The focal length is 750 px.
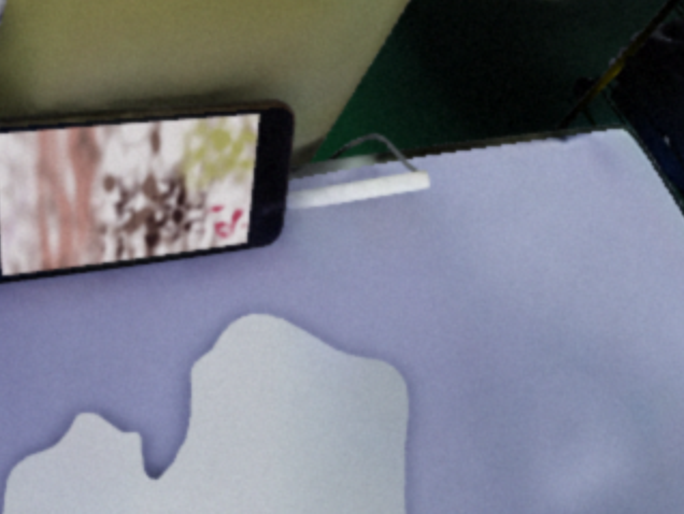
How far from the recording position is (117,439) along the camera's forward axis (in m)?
0.314

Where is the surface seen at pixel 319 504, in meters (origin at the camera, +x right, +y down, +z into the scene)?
(-0.008, 0.116, 0.340)

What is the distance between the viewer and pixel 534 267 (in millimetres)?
480

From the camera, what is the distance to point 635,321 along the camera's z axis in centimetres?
49.8

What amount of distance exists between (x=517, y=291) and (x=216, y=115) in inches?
8.92

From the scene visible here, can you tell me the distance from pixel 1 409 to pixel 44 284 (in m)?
0.066

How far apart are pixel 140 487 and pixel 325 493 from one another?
8.7cm

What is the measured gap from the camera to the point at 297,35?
13.84 inches

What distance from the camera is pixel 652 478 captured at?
17.24 inches

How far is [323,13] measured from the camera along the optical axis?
34.6 cm

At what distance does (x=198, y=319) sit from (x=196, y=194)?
0.202ft

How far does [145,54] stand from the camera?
0.307 metres

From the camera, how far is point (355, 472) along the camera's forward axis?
356 mm

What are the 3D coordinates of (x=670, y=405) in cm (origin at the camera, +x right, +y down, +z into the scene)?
(22.4, 10.5, 47.4)
